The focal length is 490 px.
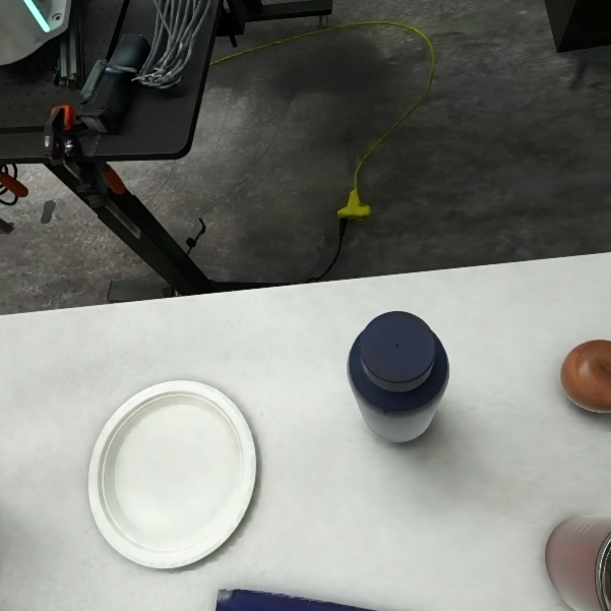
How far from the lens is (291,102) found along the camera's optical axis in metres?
1.81

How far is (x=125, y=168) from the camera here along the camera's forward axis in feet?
6.00

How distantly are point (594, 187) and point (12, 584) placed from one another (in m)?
1.66

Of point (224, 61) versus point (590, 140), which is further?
point (224, 61)

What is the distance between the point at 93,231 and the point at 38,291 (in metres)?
0.28

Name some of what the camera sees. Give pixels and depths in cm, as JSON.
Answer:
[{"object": "white plate", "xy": [204, 480], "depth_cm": 50.1}, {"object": "brown ball", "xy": [605, 374], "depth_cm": 42.5}, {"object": "tumbler", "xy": [566, 547], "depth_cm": 37.5}]

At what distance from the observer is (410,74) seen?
5.766 feet

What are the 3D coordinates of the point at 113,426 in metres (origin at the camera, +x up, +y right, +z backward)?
(-0.129, -0.206, -0.525)

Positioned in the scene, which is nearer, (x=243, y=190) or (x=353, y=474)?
(x=353, y=474)

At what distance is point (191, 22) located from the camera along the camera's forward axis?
73.8 centimetres

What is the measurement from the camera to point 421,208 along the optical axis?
1.55 m

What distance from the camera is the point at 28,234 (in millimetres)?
1791

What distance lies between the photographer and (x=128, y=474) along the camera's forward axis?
51.7cm

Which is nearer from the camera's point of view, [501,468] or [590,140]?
[501,468]

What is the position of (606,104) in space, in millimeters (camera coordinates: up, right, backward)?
(656, 981, -1574)

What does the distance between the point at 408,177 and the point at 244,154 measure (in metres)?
0.59

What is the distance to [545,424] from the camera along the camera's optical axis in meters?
0.47

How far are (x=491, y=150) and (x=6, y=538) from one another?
159.8cm
